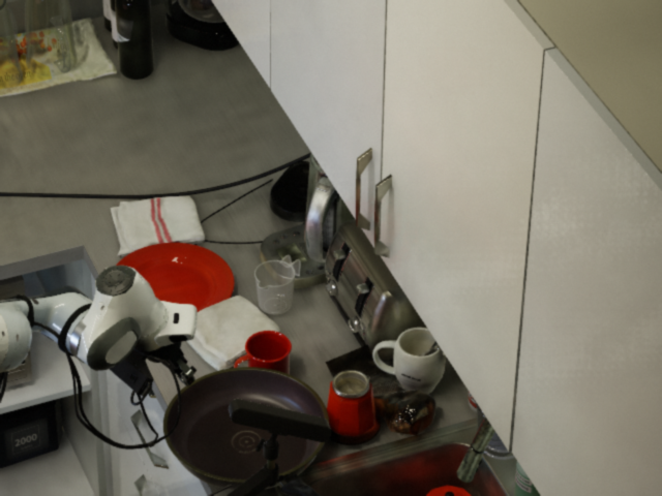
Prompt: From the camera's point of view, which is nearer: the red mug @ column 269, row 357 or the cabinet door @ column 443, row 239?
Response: The cabinet door.

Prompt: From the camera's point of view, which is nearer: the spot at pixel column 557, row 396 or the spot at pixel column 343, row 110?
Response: The spot at pixel column 557, row 396.

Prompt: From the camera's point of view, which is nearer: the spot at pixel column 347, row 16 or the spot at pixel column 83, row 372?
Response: The spot at pixel column 347, row 16.

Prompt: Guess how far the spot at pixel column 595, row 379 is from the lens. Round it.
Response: About 12 ft.

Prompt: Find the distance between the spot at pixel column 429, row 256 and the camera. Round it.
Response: About 13 ft.

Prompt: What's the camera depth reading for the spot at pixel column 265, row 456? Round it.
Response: About 13 ft.

